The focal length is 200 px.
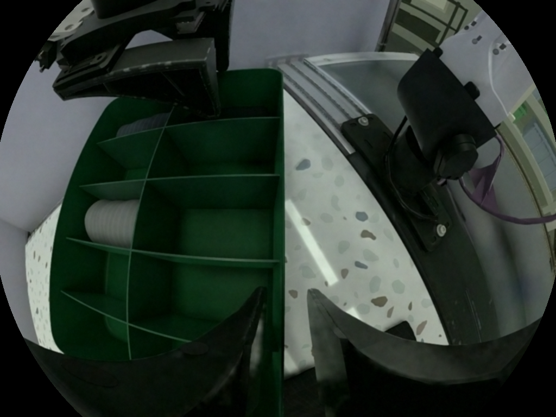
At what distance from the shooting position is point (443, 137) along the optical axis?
0.330 feet

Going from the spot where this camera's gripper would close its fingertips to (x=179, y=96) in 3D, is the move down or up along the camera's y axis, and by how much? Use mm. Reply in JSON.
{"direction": "up", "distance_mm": 124}

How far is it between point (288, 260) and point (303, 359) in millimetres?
106

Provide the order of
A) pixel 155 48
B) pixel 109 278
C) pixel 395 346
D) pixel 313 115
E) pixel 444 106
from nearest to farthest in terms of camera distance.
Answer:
pixel 395 346 < pixel 155 48 < pixel 444 106 < pixel 109 278 < pixel 313 115

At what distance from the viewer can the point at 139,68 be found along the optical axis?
0.059m

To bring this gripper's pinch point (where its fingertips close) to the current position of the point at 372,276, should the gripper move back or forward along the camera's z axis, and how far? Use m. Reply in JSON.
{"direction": "forward", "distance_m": 0.077}

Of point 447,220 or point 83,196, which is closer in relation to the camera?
point 83,196

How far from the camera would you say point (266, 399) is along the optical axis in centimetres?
9.8

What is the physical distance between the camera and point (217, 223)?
20.1cm

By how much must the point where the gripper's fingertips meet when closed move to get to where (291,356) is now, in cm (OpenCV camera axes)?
(0.8, 10.1, 5.0)

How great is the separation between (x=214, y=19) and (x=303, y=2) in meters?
0.245

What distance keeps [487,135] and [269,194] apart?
0.651 feet

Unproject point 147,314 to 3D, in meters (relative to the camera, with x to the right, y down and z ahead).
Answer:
(-0.113, 0.092, 0.128)

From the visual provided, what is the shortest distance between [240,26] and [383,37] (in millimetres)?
366

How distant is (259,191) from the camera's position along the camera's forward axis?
166mm

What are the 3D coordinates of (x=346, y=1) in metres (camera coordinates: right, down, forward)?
(0.132, -0.396, 0.210)

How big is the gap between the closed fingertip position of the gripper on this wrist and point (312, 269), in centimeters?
8.8

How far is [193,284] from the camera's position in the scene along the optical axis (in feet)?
0.584

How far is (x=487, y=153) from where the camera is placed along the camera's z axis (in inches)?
9.78

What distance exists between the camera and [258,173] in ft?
0.724

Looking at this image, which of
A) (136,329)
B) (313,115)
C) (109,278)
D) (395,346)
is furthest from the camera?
(313,115)

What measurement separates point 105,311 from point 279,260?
160 millimetres

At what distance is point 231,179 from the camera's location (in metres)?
0.146

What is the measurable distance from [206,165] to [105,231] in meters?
0.141

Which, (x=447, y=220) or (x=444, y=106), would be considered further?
(x=447, y=220)

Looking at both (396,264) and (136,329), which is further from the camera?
(396,264)

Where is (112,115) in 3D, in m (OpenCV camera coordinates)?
(-0.226, -0.127, 0.181)
